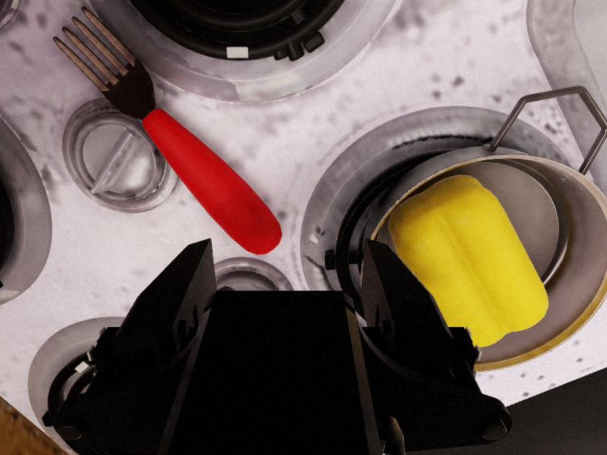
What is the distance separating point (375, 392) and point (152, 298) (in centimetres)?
6.3

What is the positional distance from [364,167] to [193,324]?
10.3 cm

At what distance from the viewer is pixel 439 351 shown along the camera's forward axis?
10.2cm

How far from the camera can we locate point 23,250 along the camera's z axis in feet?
0.689

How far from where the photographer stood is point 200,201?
190 millimetres

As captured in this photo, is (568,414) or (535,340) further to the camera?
(568,414)

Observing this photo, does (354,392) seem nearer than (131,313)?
Yes

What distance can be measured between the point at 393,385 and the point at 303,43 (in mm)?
130

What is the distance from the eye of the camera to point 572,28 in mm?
163

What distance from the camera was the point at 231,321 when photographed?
72mm

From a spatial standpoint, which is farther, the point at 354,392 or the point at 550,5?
the point at 550,5

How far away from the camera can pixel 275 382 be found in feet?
0.197

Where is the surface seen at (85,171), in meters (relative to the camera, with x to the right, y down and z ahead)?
(-0.101, -0.026, 0.191)

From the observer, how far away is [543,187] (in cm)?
17.9

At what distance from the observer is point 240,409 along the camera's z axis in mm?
56

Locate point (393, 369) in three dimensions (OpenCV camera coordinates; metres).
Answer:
(0.019, 0.029, 0.086)

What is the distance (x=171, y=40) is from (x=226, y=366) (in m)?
0.152

